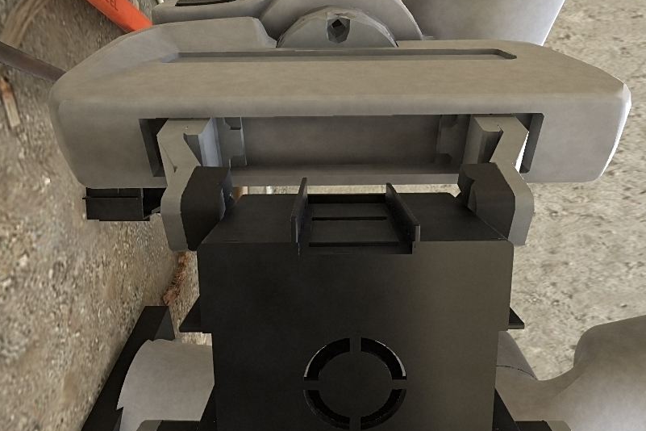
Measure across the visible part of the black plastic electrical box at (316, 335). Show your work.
Actual size ≈ 6.0 cm
Edges: (211, 335), (498, 335)
Apparent size = 498 − 211 = 287 px
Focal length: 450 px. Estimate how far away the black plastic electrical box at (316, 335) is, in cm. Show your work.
Depth = focal length × actual size ÷ apparent size = 450 × 6.0 ÷ 287 = 9.4 cm
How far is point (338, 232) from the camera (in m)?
0.102
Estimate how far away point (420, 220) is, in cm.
10.5
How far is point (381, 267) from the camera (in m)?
0.092
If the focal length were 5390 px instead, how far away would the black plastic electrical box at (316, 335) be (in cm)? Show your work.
Depth = focal length × actual size ÷ apparent size = 5390 × 6.0 ÷ 287 = 112.7 cm
